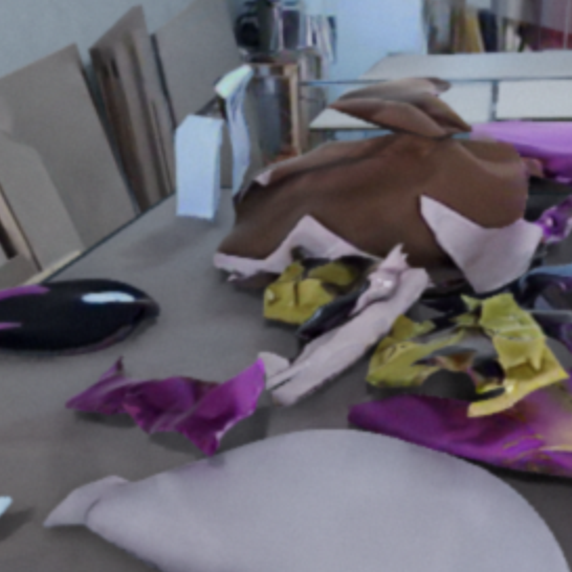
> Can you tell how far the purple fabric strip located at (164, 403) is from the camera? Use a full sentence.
Seen from the camera, the purple fabric strip located at (164, 403) lies at a depth of 19 in.
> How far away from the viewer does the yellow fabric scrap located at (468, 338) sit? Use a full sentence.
The distance between the lens and the yellow fabric scrap located at (468, 338) is 20 in.
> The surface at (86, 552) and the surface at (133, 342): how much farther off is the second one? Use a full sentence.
With the surface at (86, 552) set to zero depth, the surface at (133, 342) sits at 10 in.
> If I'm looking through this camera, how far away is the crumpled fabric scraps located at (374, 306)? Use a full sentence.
The depth of the crumpled fabric scraps located at (374, 306) is 24 in.
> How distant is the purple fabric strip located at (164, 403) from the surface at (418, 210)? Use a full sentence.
The vector from the surface at (418, 210) to the purple fabric strip located at (164, 403) has a length of 14 in.
